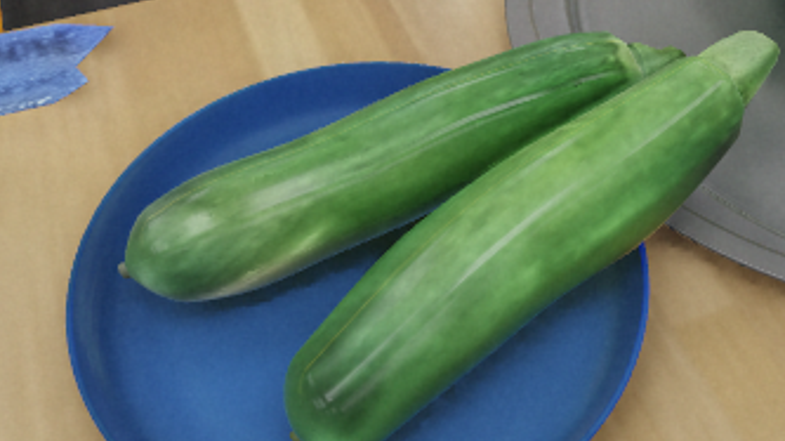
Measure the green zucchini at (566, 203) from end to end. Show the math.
Physical size ~ 19.0 cm
Opposite edges: (287, 419), (775, 44)
Size in the image = sqrt((775 - 287)**2 + (419 - 44)**2) = 615 px
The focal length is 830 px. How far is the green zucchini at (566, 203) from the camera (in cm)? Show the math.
Distance = focal length * physical size / size in the image = 830 * 19.0 / 615 = 25.6 cm
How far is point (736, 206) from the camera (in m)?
0.313
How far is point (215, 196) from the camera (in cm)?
25.4
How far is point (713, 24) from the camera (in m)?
0.373
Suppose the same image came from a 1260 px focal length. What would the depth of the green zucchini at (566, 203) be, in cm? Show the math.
Distance = focal length * physical size / size in the image = 1260 * 19.0 / 615 = 38.9 cm
